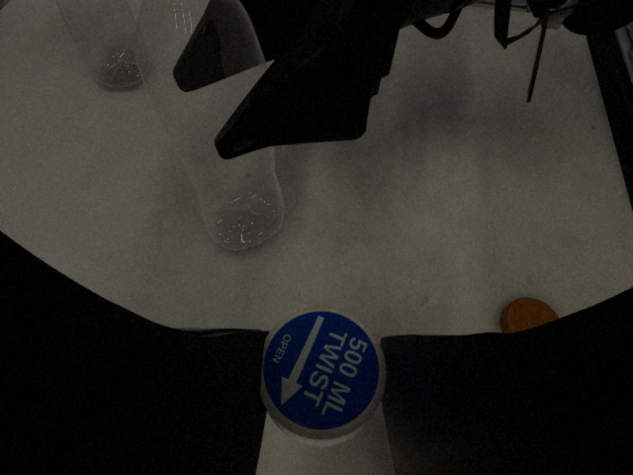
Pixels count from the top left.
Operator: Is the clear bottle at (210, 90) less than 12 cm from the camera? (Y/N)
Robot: N
